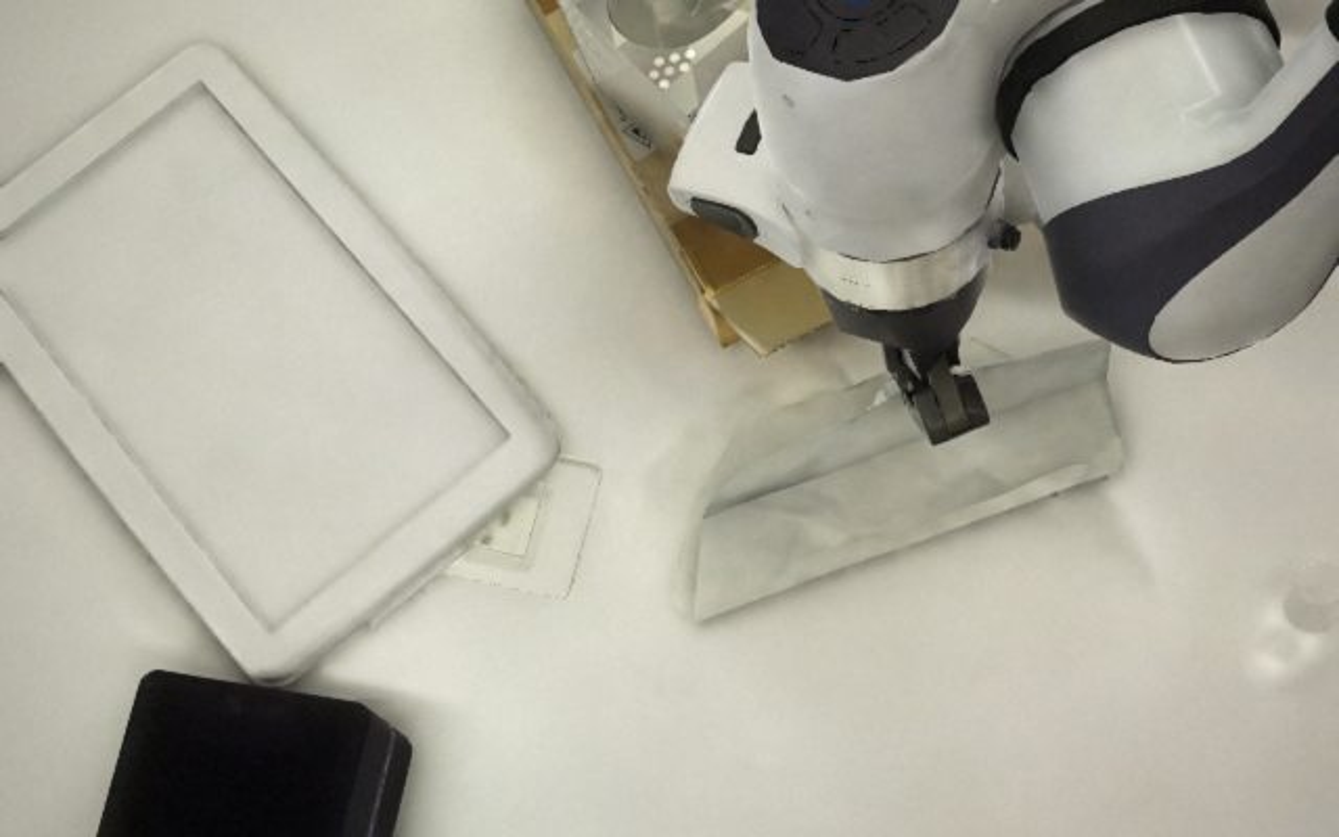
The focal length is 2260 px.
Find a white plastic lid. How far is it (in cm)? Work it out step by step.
Pixel: (283, 358)
Edges: (94, 484), (394, 238)
Span in the image = √((394 − 94)² + (484 − 238)²) = 388 px
True span ≈ 20.3 cm
Distance = focal length × true span ÷ span in the image = 2260 × 20.3 ÷ 388 = 118.2 cm
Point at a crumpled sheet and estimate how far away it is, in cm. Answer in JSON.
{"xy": [766, 517], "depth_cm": 111.2}
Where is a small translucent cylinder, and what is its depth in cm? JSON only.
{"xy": [1317, 578], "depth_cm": 104.6}
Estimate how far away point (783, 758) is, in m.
1.09
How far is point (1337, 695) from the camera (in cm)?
106.5
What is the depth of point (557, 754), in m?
1.10
